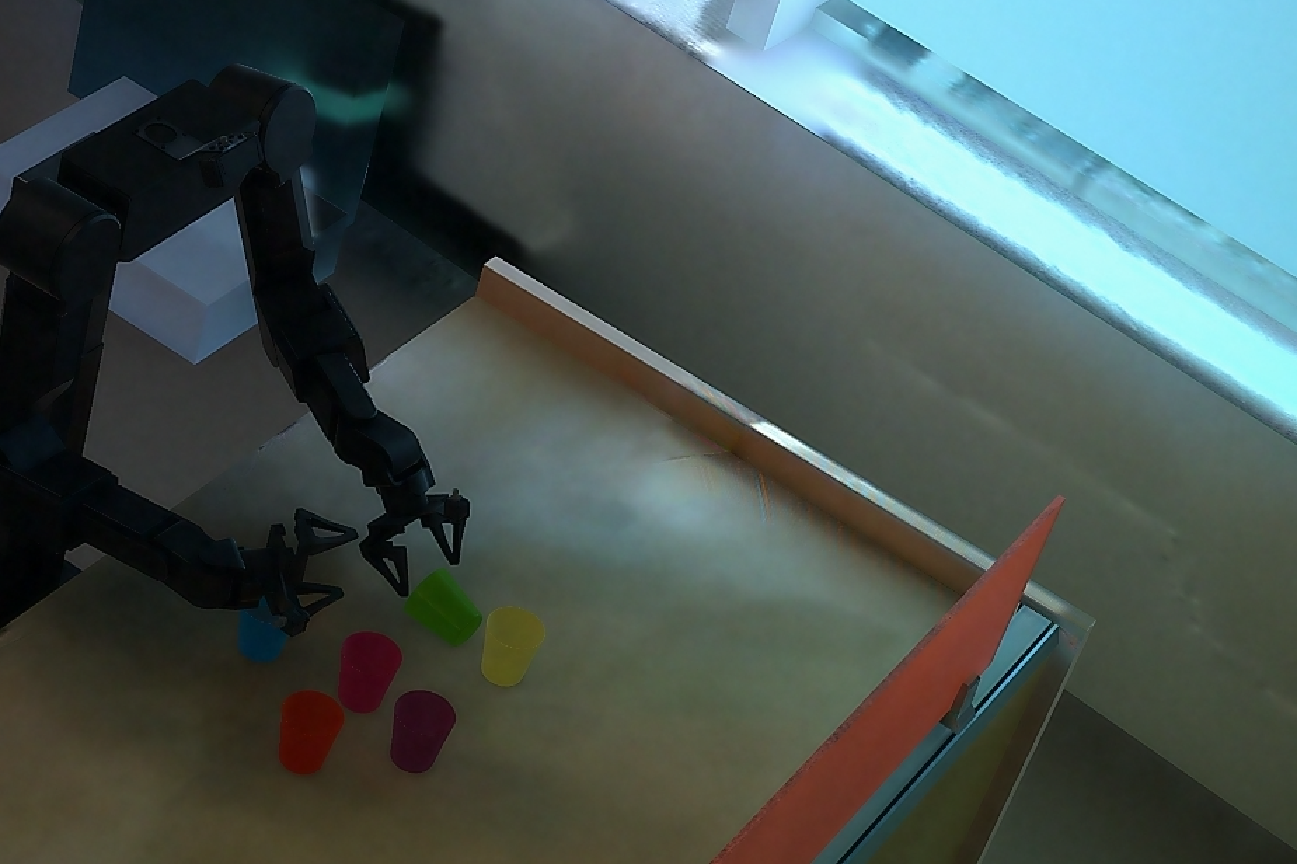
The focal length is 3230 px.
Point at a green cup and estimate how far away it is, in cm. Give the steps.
Position in the image: (459, 613)
Edge pixels: (419, 584), (471, 636)
Size in pixels = √((471 - 419)² + (636 - 584)²) = 74 px
Physical size ≈ 10.2 cm
Distance from the camera = focal length · physical size / size in pixels = 3230 · 10.2 / 74 = 445.2 cm
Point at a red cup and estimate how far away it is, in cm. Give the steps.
Position in the image: (324, 721)
Edge pixels: (308, 774), (314, 691)
Size in pixels = √((314 - 308)² + (774 - 691)²) = 83 px
Physical size ≈ 10.2 cm
Distance from the camera = focal length · physical size / size in pixels = 3230 · 10.2 / 83 = 396.9 cm
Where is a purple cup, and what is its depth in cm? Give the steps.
Position in the image: (417, 723)
Edge pixels: (419, 772), (426, 691)
Size in pixels = √((426 - 419)² + (772 - 691)²) = 81 px
Physical size ≈ 10.2 cm
Distance from the camera = focal length · physical size / size in pixels = 3230 · 10.2 / 81 = 406.7 cm
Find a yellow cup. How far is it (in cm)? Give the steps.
Position in the image: (508, 648)
Edge pixels: (508, 685), (518, 607)
Size in pixels = √((518 - 508)² + (685 - 607)²) = 79 px
Physical size ≈ 10.3 cm
Distance from the camera = focal length · physical size / size in pixels = 3230 · 10.3 / 79 = 421.1 cm
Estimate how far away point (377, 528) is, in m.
4.217
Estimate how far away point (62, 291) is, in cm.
385.4
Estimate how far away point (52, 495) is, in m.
3.992
